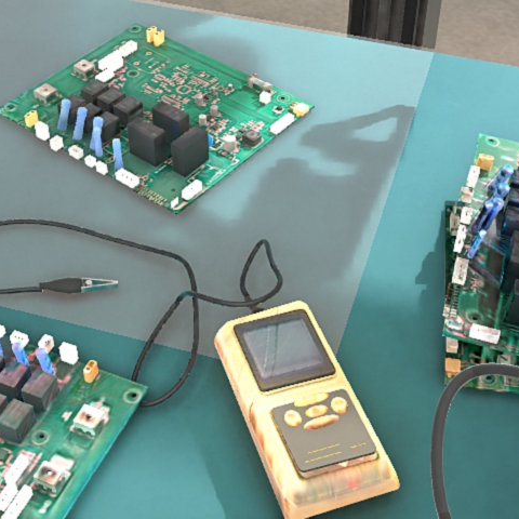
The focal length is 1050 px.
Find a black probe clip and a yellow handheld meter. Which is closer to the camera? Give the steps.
Black probe clip: pixel (76, 283), depth ~ 72.5 cm
Yellow handheld meter: pixel (305, 469), depth ~ 58.3 cm
Depths: 58.3 < 72.5
Closer: yellow handheld meter
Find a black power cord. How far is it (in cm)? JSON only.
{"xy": [461, 381], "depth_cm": 45.4}
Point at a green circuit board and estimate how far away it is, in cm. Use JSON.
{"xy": [140, 127], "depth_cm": 81.0}
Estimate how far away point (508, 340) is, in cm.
64.5
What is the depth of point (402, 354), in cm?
68.3
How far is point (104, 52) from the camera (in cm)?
93.5
